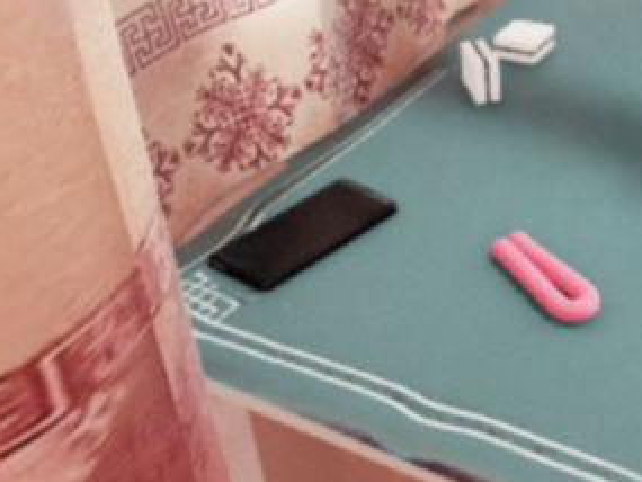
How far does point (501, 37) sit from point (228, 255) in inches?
17.59

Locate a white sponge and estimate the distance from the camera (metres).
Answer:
(519, 41), 1.253 metres

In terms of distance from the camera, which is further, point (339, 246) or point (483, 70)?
point (483, 70)

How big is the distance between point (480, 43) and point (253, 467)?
50.0 centimetres

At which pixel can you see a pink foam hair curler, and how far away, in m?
(507, 253), 0.947 m

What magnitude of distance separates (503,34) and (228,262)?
46.0 centimetres

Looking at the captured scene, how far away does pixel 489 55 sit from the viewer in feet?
3.898

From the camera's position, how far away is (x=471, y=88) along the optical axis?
1.208 m

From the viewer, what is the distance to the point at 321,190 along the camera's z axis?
1.082m

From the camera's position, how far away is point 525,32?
4.162 ft

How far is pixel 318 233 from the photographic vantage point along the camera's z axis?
1023mm

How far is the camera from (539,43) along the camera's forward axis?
1.255 meters

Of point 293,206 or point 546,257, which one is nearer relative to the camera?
point 546,257

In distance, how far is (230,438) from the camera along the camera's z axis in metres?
1.030

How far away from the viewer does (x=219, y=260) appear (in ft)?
3.309

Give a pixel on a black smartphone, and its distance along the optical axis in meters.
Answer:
(266,262), 0.996 meters

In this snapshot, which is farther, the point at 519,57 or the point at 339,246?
the point at 519,57

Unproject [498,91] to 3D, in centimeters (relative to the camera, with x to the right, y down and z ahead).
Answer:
(18.5, -15.5, 119.3)

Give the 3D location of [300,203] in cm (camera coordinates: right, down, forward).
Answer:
(-1.9, -3.4, 106.8)

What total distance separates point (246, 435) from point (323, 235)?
0.198 metres
